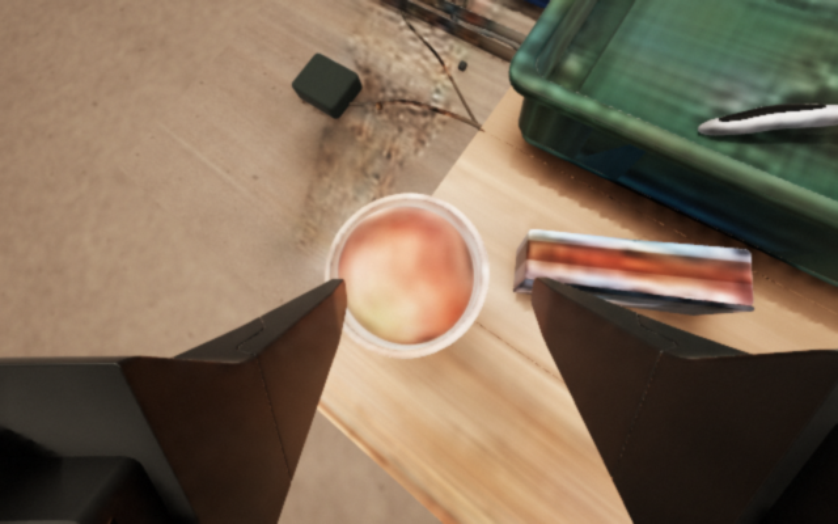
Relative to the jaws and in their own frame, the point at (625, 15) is 18.8 cm right, 14.7 cm up and 26.1 cm forward.
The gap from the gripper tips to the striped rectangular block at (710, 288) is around 19.7 cm.
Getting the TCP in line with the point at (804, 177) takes 28.7 cm right and 1.7 cm up.
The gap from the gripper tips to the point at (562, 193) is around 21.8 cm.
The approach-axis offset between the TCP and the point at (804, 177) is 14.3 cm.
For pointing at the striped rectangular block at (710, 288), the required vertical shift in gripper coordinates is down.
